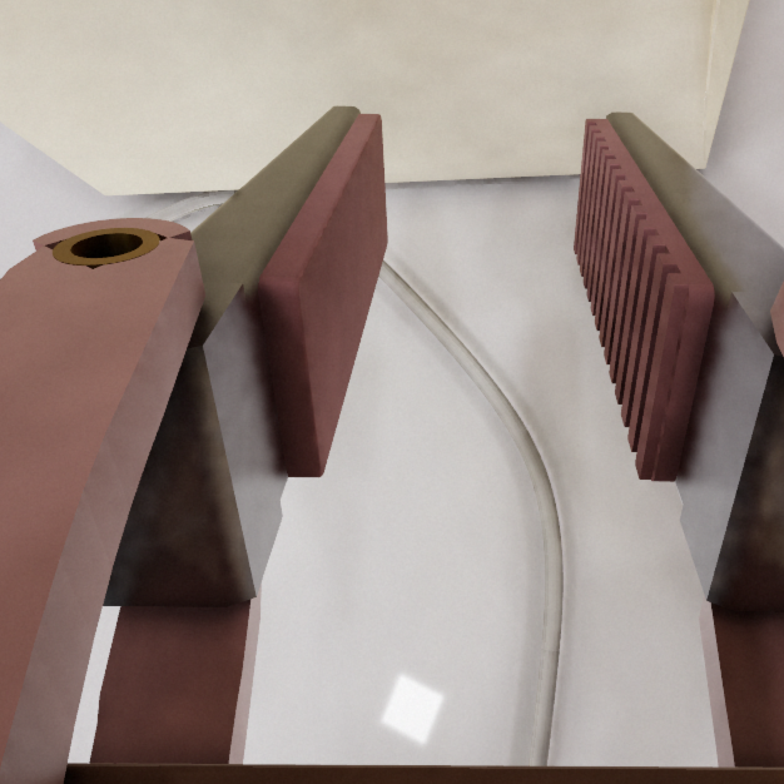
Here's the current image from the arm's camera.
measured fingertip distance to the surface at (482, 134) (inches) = 1
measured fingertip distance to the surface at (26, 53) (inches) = 3
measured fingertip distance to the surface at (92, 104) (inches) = 3
